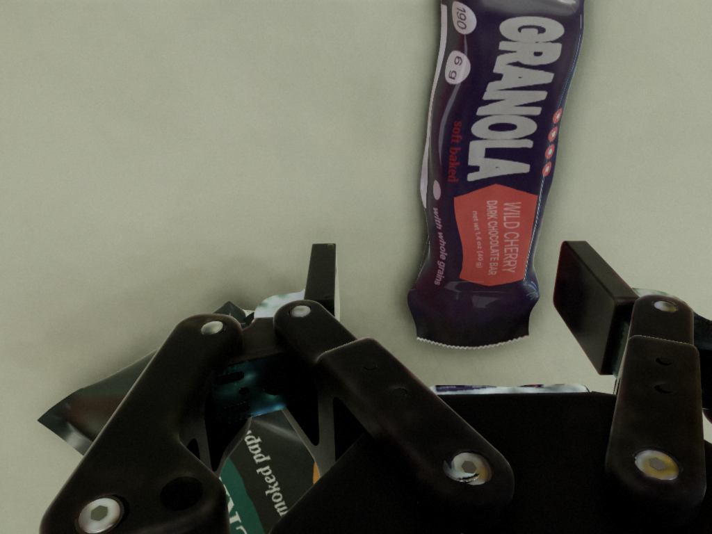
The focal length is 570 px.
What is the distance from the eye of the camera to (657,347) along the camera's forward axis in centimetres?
10.2

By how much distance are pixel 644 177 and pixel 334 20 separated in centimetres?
12.7

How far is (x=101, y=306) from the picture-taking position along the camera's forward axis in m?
0.240

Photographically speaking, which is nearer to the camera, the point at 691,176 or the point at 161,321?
the point at 691,176

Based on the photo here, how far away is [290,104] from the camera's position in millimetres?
202

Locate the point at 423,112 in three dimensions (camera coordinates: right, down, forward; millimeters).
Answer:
(24, -55, 202)

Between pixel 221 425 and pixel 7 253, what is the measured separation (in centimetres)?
16.0

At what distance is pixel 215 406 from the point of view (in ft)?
0.389

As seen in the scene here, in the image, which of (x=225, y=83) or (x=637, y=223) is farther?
(x=637, y=223)

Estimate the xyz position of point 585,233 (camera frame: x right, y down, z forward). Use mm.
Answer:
(90, -13, 222)

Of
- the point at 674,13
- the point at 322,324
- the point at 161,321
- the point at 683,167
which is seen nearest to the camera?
the point at 322,324

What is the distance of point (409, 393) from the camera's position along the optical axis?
0.091m

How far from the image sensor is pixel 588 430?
0.092 metres

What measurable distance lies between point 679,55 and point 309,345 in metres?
0.168

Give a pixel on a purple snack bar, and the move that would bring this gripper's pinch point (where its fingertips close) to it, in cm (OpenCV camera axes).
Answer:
(529,74), offset (2.9, -6.1, 0.7)

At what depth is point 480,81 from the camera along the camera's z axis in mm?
184

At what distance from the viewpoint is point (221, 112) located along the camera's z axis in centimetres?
20.4
